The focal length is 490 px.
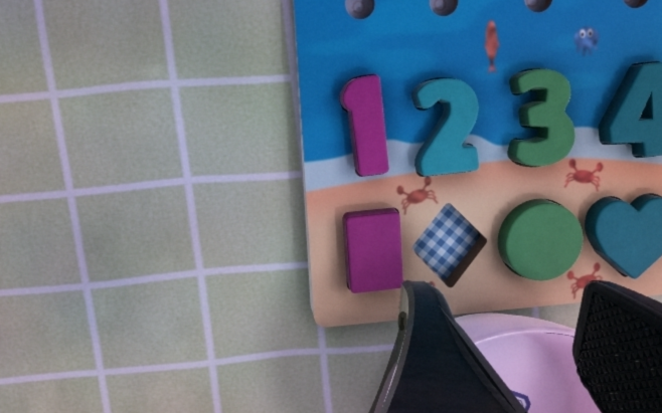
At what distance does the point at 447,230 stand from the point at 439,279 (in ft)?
0.07

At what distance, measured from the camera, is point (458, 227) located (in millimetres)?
210

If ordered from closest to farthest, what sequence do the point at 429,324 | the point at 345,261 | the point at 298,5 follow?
the point at 429,324 < the point at 298,5 < the point at 345,261

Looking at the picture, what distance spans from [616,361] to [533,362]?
13.4 centimetres

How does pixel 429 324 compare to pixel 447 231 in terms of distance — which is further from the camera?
pixel 447 231

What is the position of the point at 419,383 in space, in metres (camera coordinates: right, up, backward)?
(0.011, -0.023, -0.064)

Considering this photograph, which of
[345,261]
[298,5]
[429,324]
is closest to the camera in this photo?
[429,324]

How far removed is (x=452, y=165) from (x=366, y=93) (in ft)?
0.14

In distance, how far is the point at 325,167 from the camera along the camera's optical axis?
0.20m

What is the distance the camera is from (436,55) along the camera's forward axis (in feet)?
0.63

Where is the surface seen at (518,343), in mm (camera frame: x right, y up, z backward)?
(83, -61, -220)

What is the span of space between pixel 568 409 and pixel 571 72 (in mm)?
149

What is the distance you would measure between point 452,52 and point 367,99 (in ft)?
0.13

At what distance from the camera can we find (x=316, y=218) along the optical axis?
197 millimetres

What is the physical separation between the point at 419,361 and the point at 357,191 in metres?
0.13

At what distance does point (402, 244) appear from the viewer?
20.2 centimetres

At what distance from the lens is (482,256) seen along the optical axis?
20.6 centimetres

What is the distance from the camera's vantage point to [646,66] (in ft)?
0.63

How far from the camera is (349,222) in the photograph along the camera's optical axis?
193 millimetres

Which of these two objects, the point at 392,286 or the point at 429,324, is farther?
the point at 392,286

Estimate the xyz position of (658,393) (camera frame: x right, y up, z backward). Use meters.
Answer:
(0.058, -0.033, -0.088)

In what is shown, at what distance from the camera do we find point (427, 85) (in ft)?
0.61

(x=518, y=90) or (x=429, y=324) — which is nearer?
(x=429, y=324)
